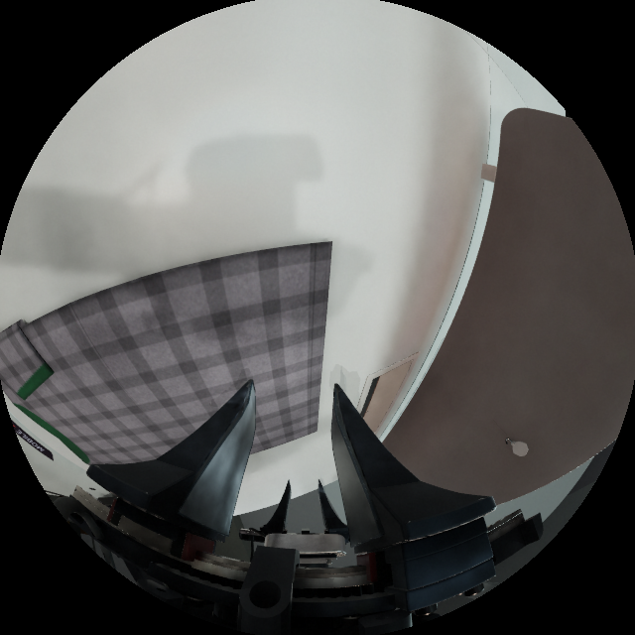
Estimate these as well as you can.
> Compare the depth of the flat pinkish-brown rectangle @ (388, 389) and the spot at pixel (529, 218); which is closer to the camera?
spot at pixel (529, 218)
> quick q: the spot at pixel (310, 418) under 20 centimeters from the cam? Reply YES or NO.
NO.
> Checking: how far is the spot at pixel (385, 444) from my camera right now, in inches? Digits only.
23.1
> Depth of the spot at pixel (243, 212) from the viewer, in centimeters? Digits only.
12.5
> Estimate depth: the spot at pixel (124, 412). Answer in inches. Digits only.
6.1
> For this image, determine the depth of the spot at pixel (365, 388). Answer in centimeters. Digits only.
33.7
